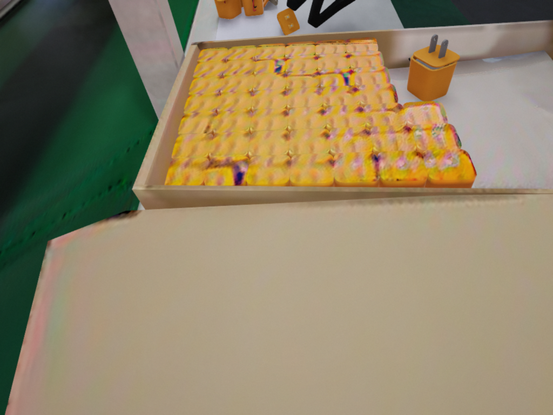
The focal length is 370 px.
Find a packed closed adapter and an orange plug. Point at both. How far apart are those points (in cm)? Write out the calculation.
Packed closed adapter: pixel (275, 137), depth ≈ 28.9 cm
Orange plug: pixel (441, 59), depth ≈ 33.3 cm
Offset in the image plane ≈ 16.9 cm
Depth offset = 33.3 - 28.9 = 4.4 cm
Total distance = √(offset in the image plane² + depth offset²) = √(16.9² + 4.4²) = 17.5 cm
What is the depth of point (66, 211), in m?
0.36
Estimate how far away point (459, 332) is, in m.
0.17
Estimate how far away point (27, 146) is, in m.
0.44
